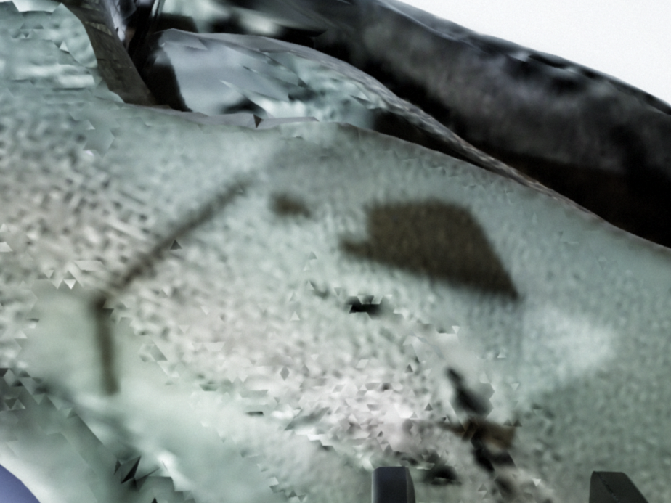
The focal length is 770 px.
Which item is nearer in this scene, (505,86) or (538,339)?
(538,339)

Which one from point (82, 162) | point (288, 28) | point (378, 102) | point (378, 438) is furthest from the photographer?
point (288, 28)

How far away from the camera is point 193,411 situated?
195mm

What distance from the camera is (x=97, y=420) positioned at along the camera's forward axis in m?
0.19

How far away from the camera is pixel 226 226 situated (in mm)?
178

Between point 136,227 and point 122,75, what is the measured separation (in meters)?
0.04

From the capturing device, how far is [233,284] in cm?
18.1

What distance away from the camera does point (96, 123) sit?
6.91 inches

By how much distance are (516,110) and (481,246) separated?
9.8 cm

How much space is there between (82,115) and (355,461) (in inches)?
4.37

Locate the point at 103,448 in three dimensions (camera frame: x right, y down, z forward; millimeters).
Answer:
(-58, 50, 194)

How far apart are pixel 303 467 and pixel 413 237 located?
69mm

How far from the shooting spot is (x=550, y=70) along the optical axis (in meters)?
0.26

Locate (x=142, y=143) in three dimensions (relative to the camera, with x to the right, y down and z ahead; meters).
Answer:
(-0.044, -0.025, 0.176)

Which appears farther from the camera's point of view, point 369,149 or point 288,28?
point 288,28

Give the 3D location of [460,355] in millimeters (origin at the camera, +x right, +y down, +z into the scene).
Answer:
(30, 25, 182)

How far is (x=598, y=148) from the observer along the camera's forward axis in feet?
0.86

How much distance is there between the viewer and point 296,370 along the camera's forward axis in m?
0.19

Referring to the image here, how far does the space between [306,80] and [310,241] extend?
0.07 meters

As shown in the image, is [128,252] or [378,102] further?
[378,102]

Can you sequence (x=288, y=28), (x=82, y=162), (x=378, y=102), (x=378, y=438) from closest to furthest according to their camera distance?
(x=82, y=162) < (x=378, y=438) < (x=378, y=102) < (x=288, y=28)

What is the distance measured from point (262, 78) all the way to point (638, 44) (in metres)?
0.15

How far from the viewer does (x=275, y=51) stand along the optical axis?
0.23 m
